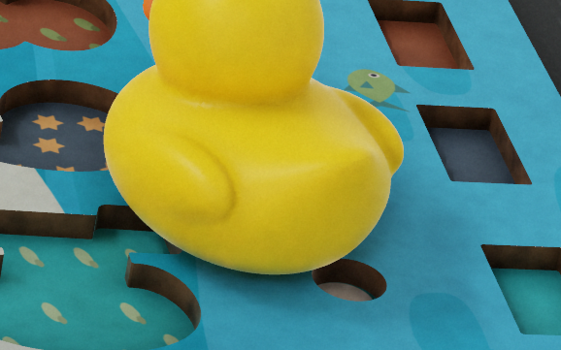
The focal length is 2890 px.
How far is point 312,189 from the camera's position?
0.428 metres

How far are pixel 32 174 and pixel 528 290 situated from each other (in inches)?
3.20

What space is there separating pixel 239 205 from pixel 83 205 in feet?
0.112

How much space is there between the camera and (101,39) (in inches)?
20.07

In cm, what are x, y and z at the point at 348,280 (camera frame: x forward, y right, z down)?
(45.5, 1.1, 1.7)

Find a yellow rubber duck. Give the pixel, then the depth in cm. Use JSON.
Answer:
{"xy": [223, 17], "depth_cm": 43.2}

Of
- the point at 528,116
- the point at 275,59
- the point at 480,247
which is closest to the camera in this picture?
the point at 275,59

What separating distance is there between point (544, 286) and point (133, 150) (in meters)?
0.073

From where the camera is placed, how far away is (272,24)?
433 millimetres

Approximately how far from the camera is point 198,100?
0.439 meters

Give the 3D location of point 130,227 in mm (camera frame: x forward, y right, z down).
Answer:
(457, -24, 8)

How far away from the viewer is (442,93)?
1.656ft

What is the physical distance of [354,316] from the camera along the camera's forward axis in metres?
0.439

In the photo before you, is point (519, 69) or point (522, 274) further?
point (519, 69)

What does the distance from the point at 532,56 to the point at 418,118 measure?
0.120ft

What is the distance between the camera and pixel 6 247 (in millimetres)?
447

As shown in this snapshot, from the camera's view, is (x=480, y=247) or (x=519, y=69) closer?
(x=480, y=247)

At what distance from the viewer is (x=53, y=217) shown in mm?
450
